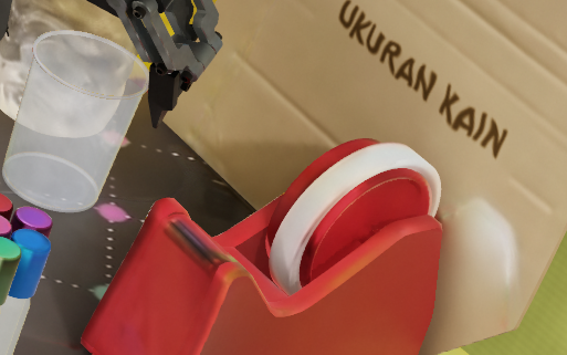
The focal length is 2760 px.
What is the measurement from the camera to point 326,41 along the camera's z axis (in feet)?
4.357

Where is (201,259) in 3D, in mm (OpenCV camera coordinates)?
(-34, 34, 1148)

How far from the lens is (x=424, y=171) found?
4.028ft

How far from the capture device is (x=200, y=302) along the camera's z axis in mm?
1148

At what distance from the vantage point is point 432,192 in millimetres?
1244

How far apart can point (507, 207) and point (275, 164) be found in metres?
0.137

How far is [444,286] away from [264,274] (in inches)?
3.60

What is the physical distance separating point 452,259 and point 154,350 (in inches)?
6.98

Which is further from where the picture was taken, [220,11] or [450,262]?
[220,11]

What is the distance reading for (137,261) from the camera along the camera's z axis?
1.172 m

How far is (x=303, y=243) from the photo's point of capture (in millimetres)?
1195

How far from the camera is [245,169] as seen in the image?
1.357m

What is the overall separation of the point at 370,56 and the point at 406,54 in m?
0.021

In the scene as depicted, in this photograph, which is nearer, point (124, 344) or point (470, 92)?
point (124, 344)

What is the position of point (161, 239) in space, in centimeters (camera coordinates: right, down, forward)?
(-5.1, 2.6, 116.2)

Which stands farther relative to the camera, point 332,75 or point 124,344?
point 332,75

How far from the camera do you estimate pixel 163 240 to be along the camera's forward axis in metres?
1.162
